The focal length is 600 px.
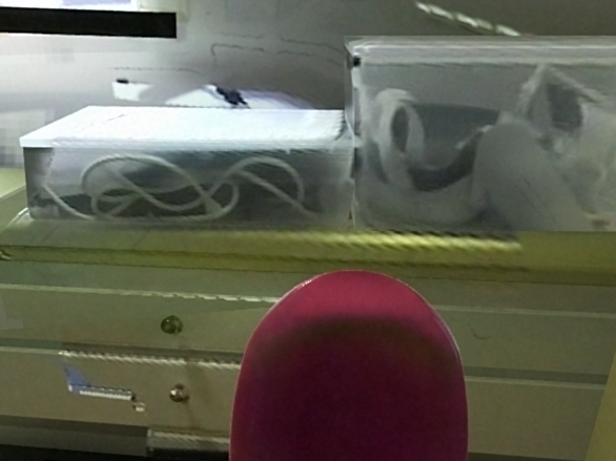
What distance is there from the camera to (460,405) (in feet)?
0.178

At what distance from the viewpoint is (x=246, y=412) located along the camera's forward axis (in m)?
0.054

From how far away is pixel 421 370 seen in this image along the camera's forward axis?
0.053m

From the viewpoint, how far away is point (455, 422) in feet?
0.178

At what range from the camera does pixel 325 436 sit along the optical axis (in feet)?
0.177

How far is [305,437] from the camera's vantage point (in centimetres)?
5.4

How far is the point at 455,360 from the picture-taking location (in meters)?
0.053

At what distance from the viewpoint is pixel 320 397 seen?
53 millimetres
